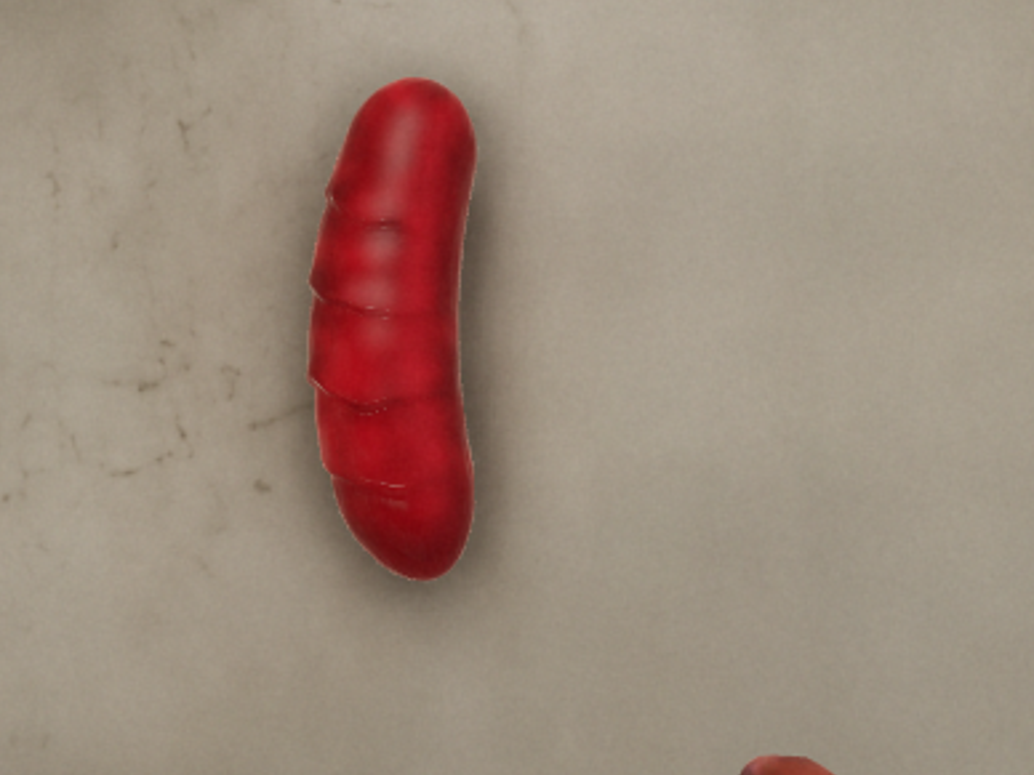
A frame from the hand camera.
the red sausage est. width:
2.7 cm
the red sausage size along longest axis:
9.0 cm
